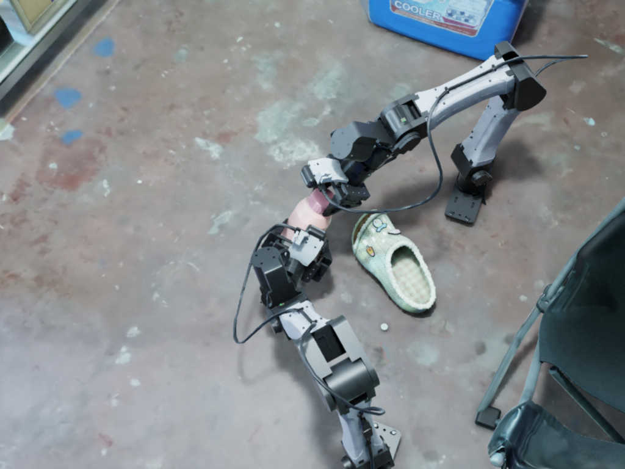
Q1. Going by depth from the camera, is the surface at (x=164, y=85) the nearer one relative to the pale green clog near (x=389, y=268)? Write 1 for yes and 0 for no.
A1. 0

Q2. How far away does the surface at (x=491, y=223) sit from the point where this was shot?
A2. 1.78 m

Q3. What distance separates the black folding camp chair near (x=577, y=297) from the camera?
A3. 1.35 m

